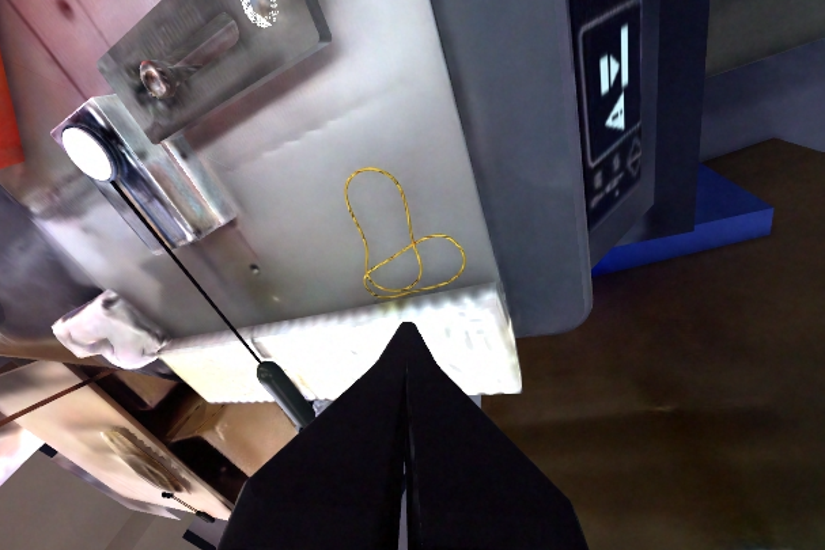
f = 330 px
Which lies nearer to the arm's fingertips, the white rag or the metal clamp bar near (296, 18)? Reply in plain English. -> The metal clamp bar — that one's closer.
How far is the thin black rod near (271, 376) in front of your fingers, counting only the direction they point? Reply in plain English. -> The thin black rod near (271, 376) is 6.7 centimetres ahead.
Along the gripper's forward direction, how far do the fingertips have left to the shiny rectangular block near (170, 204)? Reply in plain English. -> Roughly 7.0 centimetres ahead of the tips.
